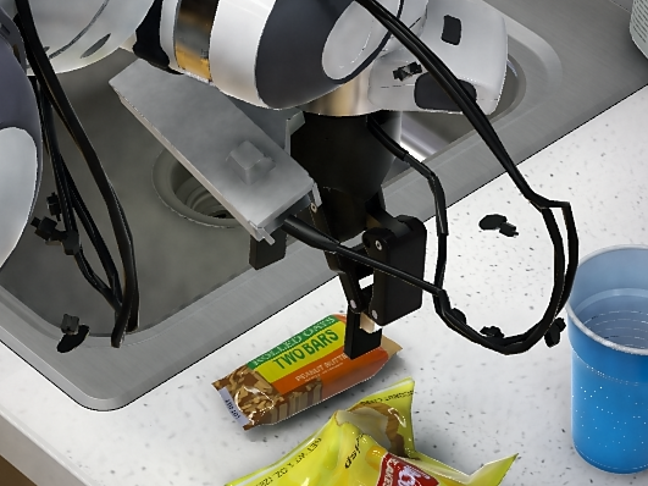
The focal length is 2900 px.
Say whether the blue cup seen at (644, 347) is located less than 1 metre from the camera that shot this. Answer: No
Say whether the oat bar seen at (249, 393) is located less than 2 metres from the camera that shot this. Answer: Yes
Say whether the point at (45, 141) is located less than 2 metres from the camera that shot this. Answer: Yes
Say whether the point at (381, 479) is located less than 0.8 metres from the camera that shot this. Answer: No
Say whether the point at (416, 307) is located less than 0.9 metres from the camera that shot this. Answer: No
